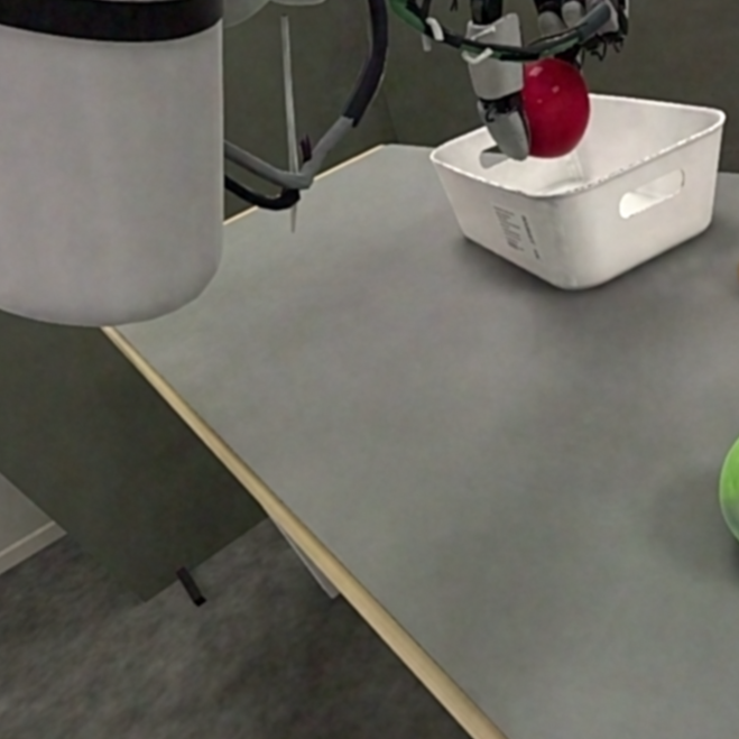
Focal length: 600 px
deeper of the white plastic basket located at (580, 236) and the spot at (286, 181): the white plastic basket located at (580, 236)
which farther the spot at (357, 441) vs the spot at (216, 717): the spot at (216, 717)
camera depth of the spot at (716, 18): 79 centimeters
the spot at (733, 485) behind the spot at (29, 218) (depth): 10 centimeters
the spot at (286, 181)–the white plastic basket located at (580, 236) distance: 32 centimeters
camera depth of the spot at (393, 699): 111 centimeters
direct distance the spot at (393, 699)–the spot at (357, 441): 86 centimeters
